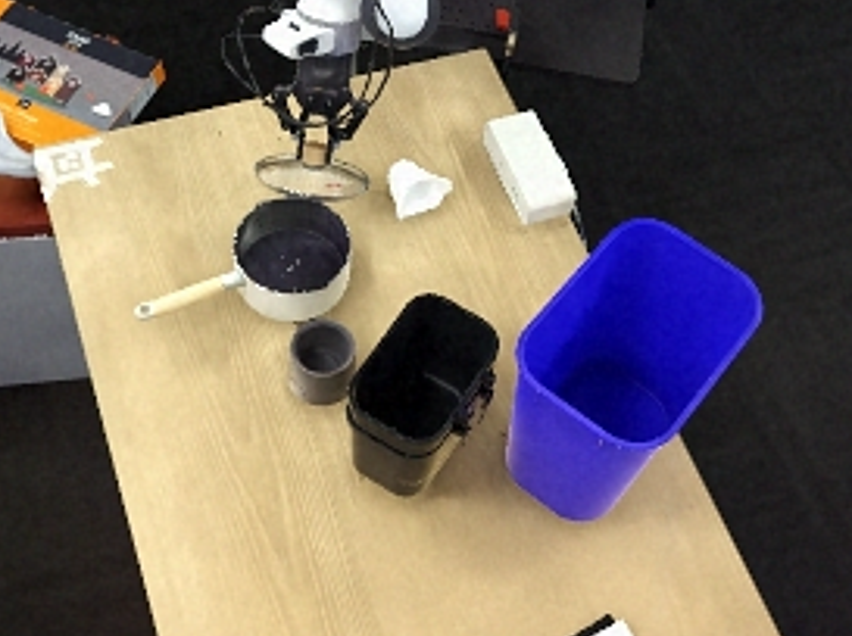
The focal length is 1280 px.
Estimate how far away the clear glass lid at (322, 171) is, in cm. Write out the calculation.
True size ≈ 16.4 cm
Opposite edges: (252, 171), (364, 171)
Apparent size = 364 - 252 = 112 px
Depth = focal length * true size / apparent size = 1280 * 16.4 / 112 = 187.4 cm
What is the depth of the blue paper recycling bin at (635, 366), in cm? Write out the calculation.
True size ≈ 38.9 cm
Opposite edges: (515, 483), (710, 249)
Apparent size = sqrt((710 - 515)^2 + (483 - 249)^2) = 305 px
Depth = focal length * true size / apparent size = 1280 * 38.9 / 305 = 163.3 cm
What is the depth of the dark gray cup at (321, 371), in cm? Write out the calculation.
True size ≈ 11.5 cm
Opposite edges: (321, 318), (321, 405)
Apparent size = 405 - 318 = 87 px
Depth = focal length * true size / apparent size = 1280 * 11.5 / 87 = 169.2 cm
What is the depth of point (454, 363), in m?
1.672
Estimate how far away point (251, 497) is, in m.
1.654
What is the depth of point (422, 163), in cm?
195.6
